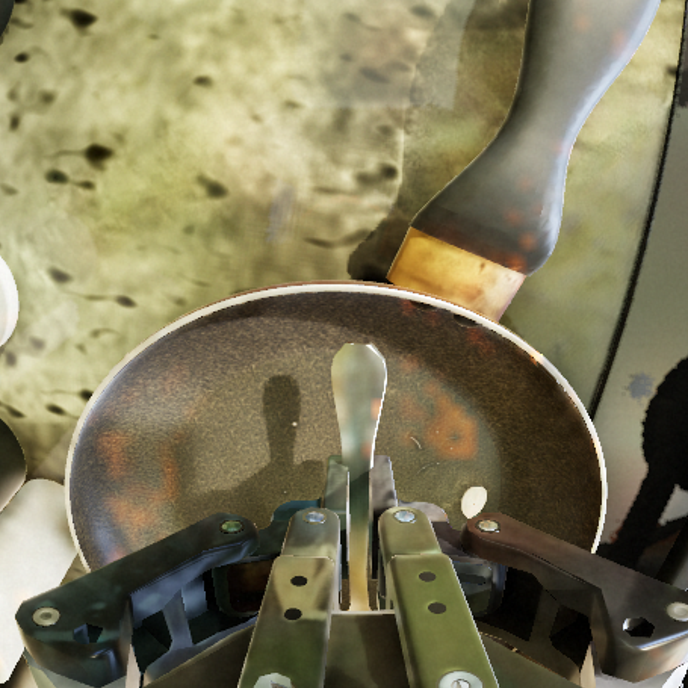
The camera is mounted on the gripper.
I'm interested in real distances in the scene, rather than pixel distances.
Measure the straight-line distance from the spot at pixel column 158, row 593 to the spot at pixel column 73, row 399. Around 13.5 cm
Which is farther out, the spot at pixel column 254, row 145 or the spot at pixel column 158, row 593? The spot at pixel column 254, row 145
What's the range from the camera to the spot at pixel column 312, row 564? Around 9.5 cm
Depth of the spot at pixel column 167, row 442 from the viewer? Around 20.3 cm
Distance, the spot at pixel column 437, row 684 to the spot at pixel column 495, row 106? Around 16.7 cm
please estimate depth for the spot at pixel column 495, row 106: Around 16.6 cm
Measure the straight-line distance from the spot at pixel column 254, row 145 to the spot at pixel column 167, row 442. Around 11.6 cm
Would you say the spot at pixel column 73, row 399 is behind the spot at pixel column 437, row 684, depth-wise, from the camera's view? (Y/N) Y
